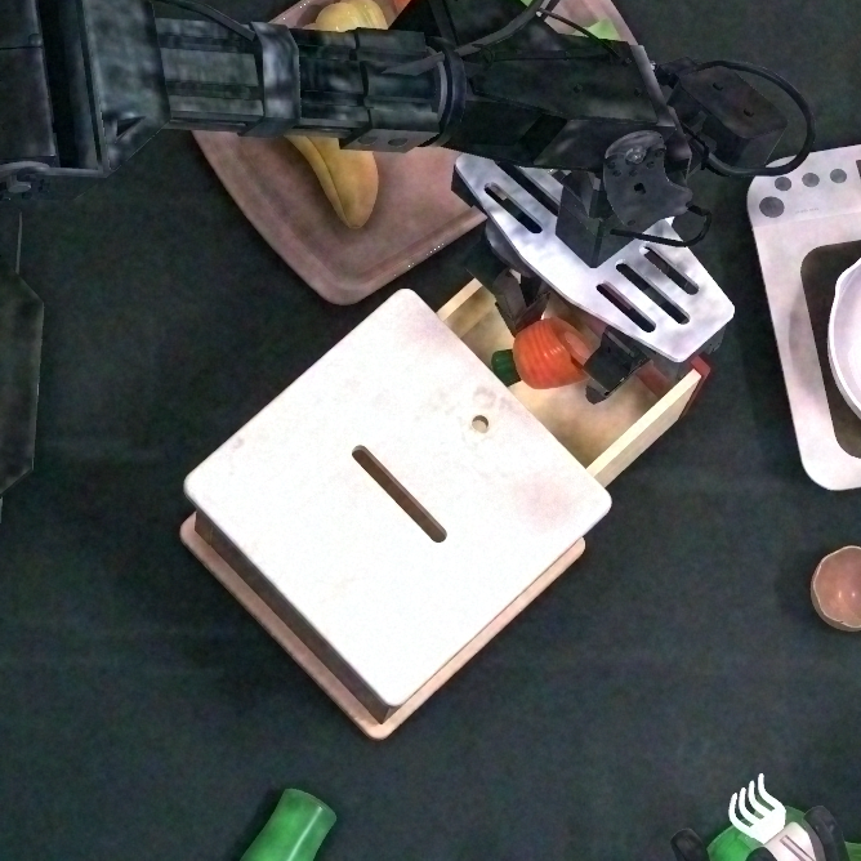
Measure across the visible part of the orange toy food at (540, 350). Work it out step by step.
True span: about 3.3 cm
Opposite edges: (533, 323), (551, 387)
Apparent span = sqrt((551 - 533)^2 + (387 - 323)^2) = 66 px
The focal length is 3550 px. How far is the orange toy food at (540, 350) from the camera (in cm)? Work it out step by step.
Depth = focal length * true span / apparent span = 3550 * 3.3 / 66 = 177.5 cm
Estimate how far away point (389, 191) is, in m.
1.84
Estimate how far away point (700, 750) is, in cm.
179.1
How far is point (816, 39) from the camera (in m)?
1.90
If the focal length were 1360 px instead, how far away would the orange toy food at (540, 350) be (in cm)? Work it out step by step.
Depth = focal length * true span / apparent span = 1360 * 3.3 / 66 = 68.0 cm
